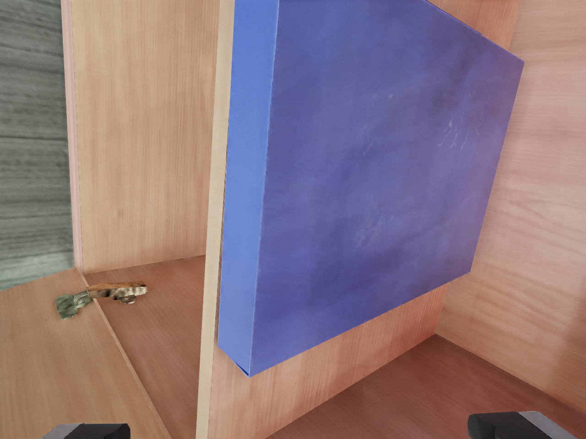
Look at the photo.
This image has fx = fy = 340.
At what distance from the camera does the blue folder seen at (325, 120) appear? 19.1 cm
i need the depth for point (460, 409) 36.4 cm
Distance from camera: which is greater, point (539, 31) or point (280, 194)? point (539, 31)
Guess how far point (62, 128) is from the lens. 54.1 cm
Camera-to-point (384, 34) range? 20.4 cm
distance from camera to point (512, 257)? 41.9 cm
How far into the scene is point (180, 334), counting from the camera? 43.1 cm
